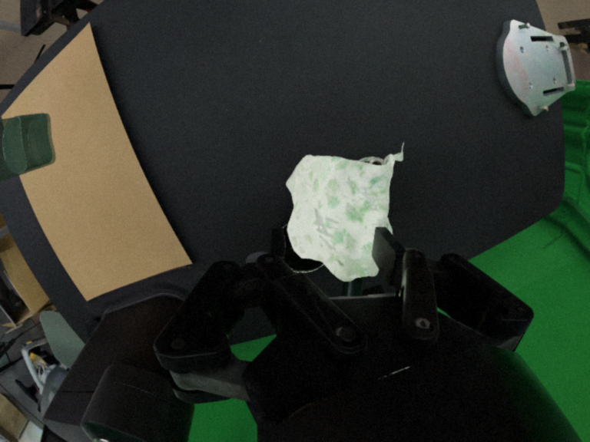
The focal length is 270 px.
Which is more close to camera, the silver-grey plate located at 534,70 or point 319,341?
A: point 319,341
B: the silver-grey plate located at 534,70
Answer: A
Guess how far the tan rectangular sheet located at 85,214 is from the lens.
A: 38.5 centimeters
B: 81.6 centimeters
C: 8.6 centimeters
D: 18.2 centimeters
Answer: A
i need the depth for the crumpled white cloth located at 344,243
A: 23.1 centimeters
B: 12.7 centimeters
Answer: A
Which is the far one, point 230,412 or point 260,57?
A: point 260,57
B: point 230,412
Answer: B
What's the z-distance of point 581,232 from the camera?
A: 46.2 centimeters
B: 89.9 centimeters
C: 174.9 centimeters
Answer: A
